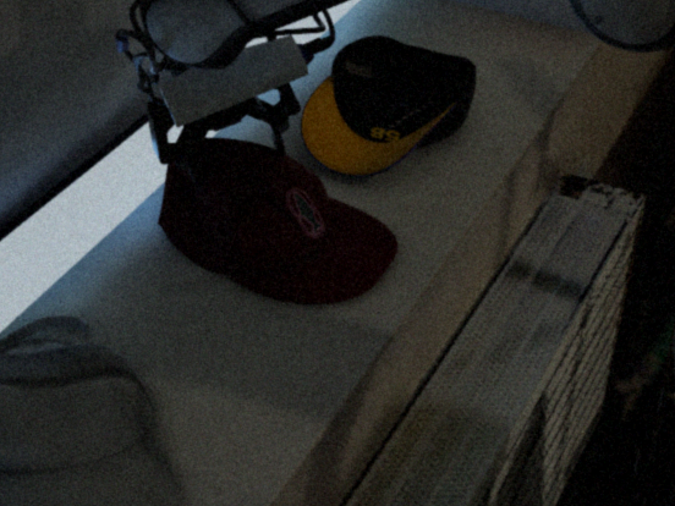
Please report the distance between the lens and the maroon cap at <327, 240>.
4.7 ft
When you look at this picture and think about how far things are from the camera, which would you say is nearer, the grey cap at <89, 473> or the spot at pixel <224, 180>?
the grey cap at <89, 473>
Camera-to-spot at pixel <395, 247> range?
4.7 ft
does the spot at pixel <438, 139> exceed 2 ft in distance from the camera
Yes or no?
yes
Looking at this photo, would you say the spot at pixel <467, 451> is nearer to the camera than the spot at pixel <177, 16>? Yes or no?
no
